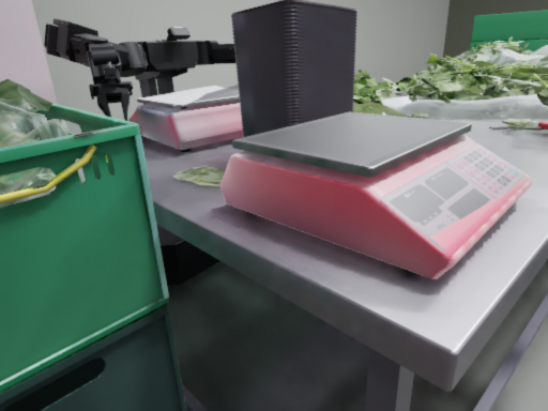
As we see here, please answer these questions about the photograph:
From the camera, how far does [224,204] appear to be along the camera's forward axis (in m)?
0.599

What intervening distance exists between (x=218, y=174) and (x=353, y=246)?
0.380m

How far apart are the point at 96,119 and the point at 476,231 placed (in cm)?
58.1

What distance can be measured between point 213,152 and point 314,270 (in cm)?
56.1

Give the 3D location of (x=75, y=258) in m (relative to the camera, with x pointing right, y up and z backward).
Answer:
(-0.282, -0.075, -0.543)

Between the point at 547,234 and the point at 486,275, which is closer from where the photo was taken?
the point at 486,275

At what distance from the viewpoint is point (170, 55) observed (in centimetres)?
164.4

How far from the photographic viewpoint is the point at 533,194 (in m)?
0.588

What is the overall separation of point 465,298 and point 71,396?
0.586 metres

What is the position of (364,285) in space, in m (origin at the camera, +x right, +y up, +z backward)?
(0.091, -0.080, -0.385)

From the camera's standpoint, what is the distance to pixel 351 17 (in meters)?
0.706

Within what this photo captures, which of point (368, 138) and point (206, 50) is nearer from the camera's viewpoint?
point (368, 138)

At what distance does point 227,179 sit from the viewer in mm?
544

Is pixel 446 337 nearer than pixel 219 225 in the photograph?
Yes

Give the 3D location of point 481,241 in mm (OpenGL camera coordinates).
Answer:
(248, -43, -459)

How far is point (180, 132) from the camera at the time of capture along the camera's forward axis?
2.868ft

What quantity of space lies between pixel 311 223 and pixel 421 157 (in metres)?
0.163

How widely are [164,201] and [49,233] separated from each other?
170 millimetres

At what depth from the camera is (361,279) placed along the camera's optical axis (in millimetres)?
394

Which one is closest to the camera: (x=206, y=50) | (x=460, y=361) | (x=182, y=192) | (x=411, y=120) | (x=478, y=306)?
(x=460, y=361)

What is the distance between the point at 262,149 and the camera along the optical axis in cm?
48.3

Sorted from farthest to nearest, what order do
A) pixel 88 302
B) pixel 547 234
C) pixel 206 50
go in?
pixel 206 50 → pixel 88 302 → pixel 547 234

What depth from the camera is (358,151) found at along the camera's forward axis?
1.469 ft
